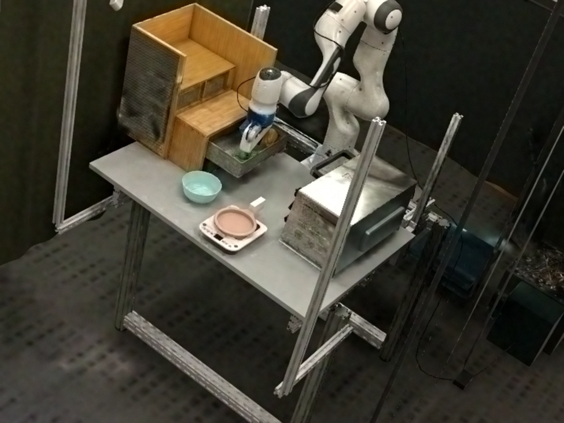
<question>What's the camera depth reading for the white induction cooker at pixel column 219, row 242, in meters? A rough figure will do. Leave out the unit.</question>
<answer>2.8</answer>
<question>What's the camera depth reading for point column 345, row 416, in meters? A rough figure will do. Leave out the unit.</question>
<answer>3.5</answer>
<question>What's the camera depth reading for the turquoise bowl at pixel column 203, row 182, in meters? A rough figure will do. Leave out the unit.</question>
<answer>3.0</answer>
<question>What's the camera depth reading for the pink pan at pixel column 237, row 226, in meters? A rough figure will do. Leave out the unit.</question>
<answer>2.8</answer>
<question>What's the camera depth reading for point column 530, row 172, in meters? A rough figure will do. Leave out the unit.</question>
<answer>3.7</answer>
<question>What's the camera depth reading for point column 373, row 16, in meters? A rough figure will do. Leave out the unit.</question>
<answer>2.9</answer>
<question>Tell me whether point column 429, row 12 is closer to the camera than point column 306, row 407. (Y/N)</question>
<answer>N</answer>
<question>Say the depth of point column 523, row 315. I need it in meters. A rough figure will do. Leave out the unit.</question>
<answer>3.9</answer>
